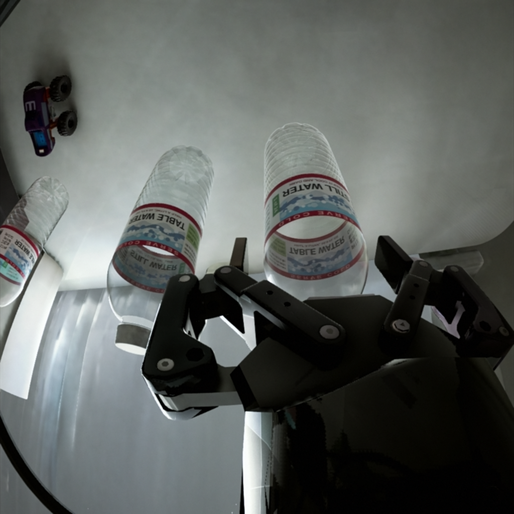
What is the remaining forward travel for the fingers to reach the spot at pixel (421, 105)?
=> Close to 85 millimetres.
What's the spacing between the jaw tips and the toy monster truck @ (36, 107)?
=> I'd put it at 272 millimetres.
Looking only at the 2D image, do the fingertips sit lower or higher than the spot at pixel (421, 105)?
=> In the 2D image, the fingertips appear lower than the spot at pixel (421, 105).
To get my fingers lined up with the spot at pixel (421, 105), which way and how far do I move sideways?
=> Best guess: 125 millimetres right.
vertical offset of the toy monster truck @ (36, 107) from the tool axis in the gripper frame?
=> You'd move 123 millimetres up.
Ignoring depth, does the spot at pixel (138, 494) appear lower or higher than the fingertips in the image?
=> The spot at pixel (138, 494) is lower in the image.
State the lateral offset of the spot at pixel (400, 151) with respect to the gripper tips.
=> From here, 117 millimetres right.
